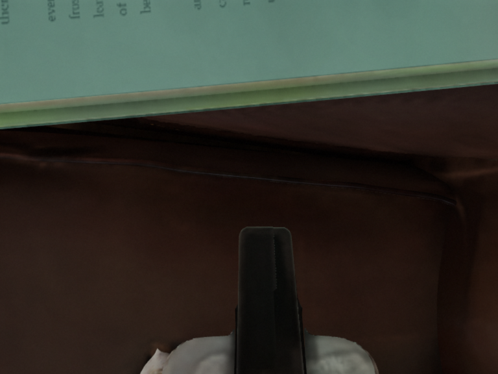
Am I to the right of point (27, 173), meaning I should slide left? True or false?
true
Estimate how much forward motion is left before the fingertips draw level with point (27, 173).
about 20.7 cm
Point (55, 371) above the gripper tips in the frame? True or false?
false
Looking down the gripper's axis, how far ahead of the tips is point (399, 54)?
about 4.4 cm
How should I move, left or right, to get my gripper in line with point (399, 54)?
right
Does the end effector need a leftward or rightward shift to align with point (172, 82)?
left
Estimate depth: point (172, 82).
about 14.1 cm
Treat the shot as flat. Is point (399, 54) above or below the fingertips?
above
